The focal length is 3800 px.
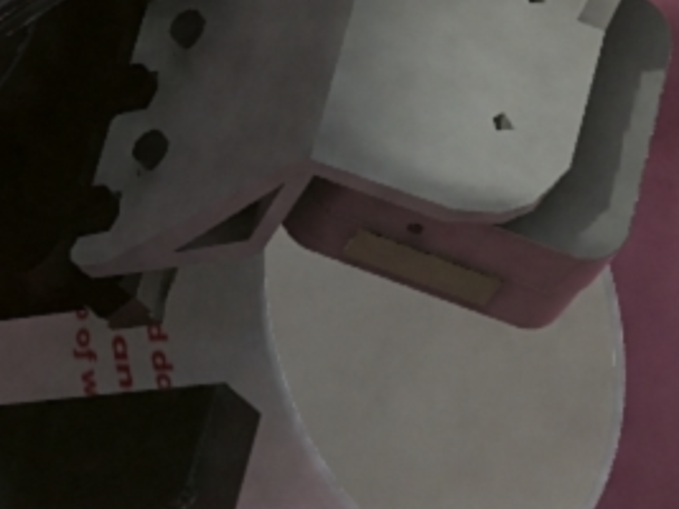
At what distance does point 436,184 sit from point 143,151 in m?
0.050

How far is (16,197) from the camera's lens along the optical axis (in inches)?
20.39

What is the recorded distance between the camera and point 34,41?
0.520 metres

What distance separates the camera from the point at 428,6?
485 mm

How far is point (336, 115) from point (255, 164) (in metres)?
0.013

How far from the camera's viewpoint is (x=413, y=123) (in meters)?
0.477

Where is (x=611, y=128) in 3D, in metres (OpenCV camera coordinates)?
(0.035, -0.016, 0.493)

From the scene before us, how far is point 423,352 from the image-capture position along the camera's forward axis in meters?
0.621

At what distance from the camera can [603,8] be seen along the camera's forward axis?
0.490m

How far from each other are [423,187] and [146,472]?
63 millimetres

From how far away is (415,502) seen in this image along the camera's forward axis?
0.612 meters

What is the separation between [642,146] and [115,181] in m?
0.072

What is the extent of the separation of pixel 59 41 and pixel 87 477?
0.199 ft

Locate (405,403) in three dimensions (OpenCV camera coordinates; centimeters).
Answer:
(1.1, 2.4, 62.3)

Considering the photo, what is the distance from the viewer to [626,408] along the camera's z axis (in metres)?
0.693

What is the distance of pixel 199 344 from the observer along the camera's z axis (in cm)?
54.7

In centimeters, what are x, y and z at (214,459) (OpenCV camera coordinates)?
(-1.7, 2.7, 50.6)

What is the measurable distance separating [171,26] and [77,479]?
6.3 cm
